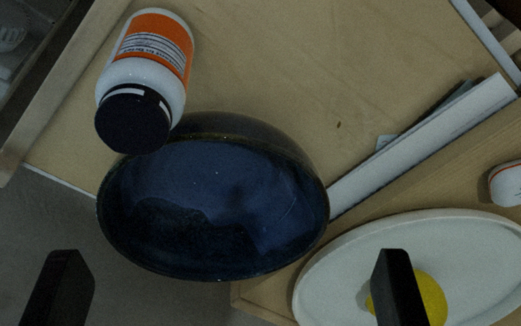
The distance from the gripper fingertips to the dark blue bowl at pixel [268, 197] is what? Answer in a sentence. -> From the fingertips, the distance to the dark blue bowl comes to 26.6cm.
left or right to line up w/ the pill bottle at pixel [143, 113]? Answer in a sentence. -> In the photo, the pill bottle is found to the left of the gripper.
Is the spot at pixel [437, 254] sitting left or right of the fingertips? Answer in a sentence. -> For alignment with the spot at pixel [437, 254], the direction of travel is right.
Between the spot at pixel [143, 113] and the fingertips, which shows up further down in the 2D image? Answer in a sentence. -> In the 2D image, the fingertips appear further down.
